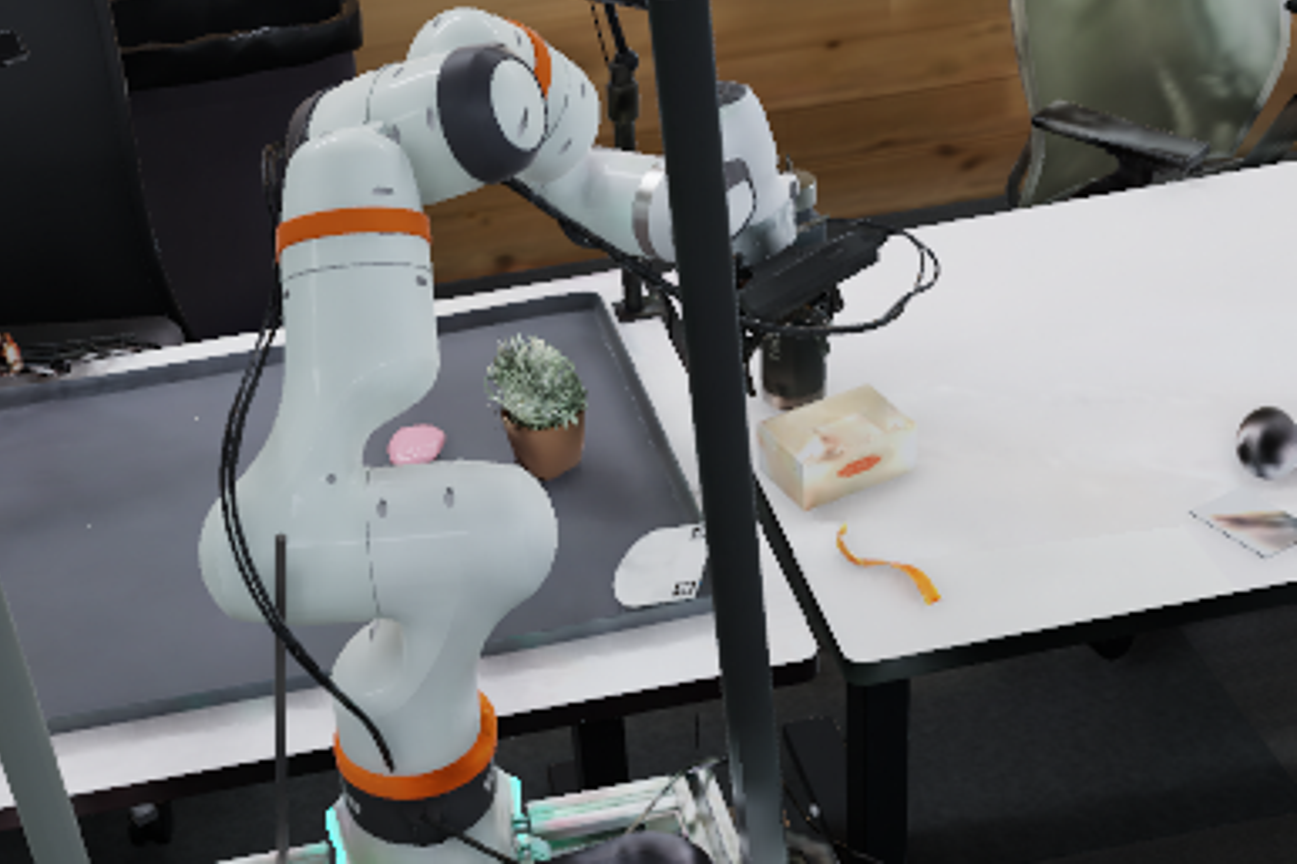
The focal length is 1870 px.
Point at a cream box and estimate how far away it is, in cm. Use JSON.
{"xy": [871, 445], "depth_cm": 188.5}
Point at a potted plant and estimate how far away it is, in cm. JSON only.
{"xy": [532, 435], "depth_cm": 192.9}
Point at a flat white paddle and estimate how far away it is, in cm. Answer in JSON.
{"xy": [680, 569], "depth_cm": 178.4}
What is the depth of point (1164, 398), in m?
1.98
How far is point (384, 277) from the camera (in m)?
1.32
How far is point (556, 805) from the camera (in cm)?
158.8
